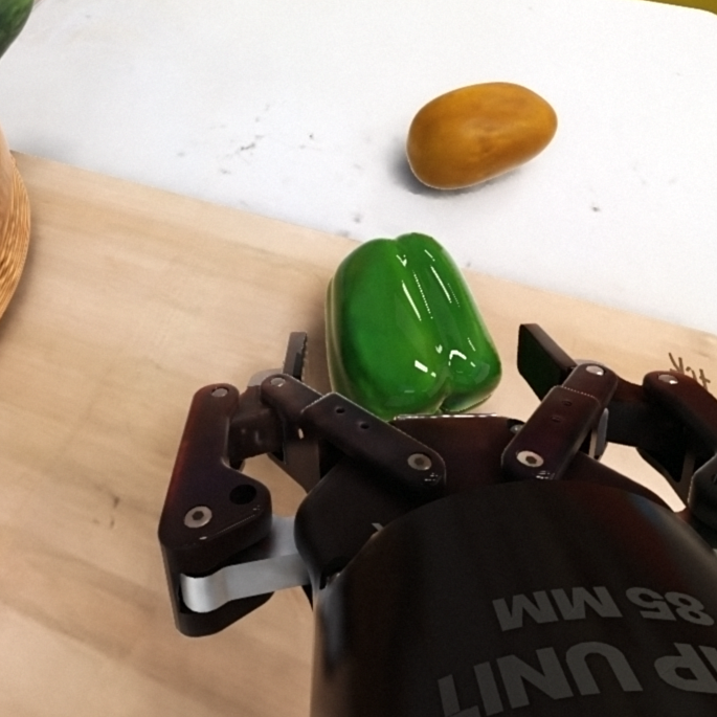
(1) What's the depth to pixel (570, 516)? Use cm. No need to be exact. Say it as you would aloud.
Solution: eight centimetres
(2) How much further from the lens than pixel (602, 503) is the yellow-brown potato at (458, 144)? Use cm. No need to be exact. Say it as you would aloud.
Solution: seventeen centimetres
(3) I want to know how far pixel (127, 605) is from the camera. Use cm. No need to be exact. Say it as you would aloud.
Solution: twenty-two centimetres
